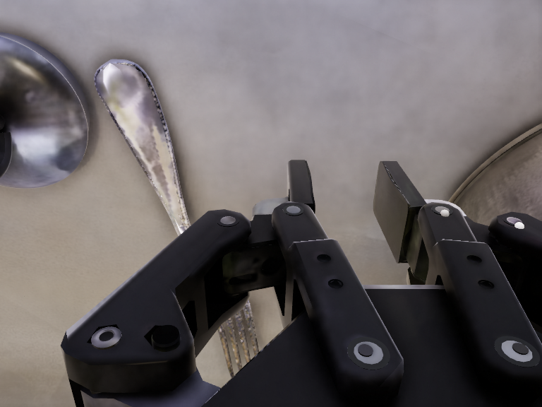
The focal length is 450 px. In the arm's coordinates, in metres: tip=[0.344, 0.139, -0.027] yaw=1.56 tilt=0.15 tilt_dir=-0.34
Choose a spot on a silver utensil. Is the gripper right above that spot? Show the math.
Silver utensil: pixel (119, 85)
Going straight down, the gripper lands at: (329, 120)
Offset right in the image ≈ -0.097 m
Offset up in the image ≈ 0.017 m
Image right, in the arm's axes = (cos(yaw), sin(yaw)) = (cos(1.56), sin(1.56)) = (0.011, 1.000)
Image up, in the arm's axes = (-sin(yaw), cos(yaw)) = (-1.000, 0.011)
Move = offset right · image right + offset up · image up = -0.097 · (0.011, 1.000) + 0.017 · (-1.000, 0.011) = (-0.018, -0.097) m
Target = tip + move = (0.344, 0.139) + (-0.018, -0.097) = (0.326, 0.042) m
Length of the move = √((-0.018)² + (-0.097)²) = 0.099 m
Lined up (within 0.02 m)? 0.099 ≥ 0.02, so no
